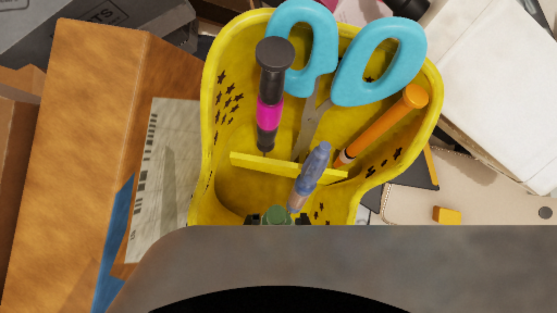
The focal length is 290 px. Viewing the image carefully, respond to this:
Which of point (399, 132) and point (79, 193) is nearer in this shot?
point (79, 193)

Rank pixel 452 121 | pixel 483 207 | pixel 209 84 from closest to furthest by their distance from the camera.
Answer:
pixel 209 84
pixel 452 121
pixel 483 207

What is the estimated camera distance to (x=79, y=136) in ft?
0.510

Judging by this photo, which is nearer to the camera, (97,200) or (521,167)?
(97,200)

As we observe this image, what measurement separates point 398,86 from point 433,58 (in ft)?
0.133

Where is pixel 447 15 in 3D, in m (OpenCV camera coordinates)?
(0.092, -0.076, 0.157)

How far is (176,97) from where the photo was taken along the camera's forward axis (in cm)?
18.7

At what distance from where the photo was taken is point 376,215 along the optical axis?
26.9cm

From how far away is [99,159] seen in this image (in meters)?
0.153

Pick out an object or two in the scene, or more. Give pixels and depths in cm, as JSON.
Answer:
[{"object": "blue scissors", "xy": [370, 36], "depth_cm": 12.2}, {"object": "orange screwdriver", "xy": [391, 115], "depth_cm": 15.6}]

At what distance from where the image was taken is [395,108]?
15.2 cm

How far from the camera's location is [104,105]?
153 mm

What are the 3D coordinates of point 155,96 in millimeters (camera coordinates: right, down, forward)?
(-70, -34, 165)

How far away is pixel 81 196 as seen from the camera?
0.509 ft

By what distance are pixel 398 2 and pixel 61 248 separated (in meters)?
0.235

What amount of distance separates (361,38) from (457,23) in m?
0.074

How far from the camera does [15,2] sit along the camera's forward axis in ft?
0.541
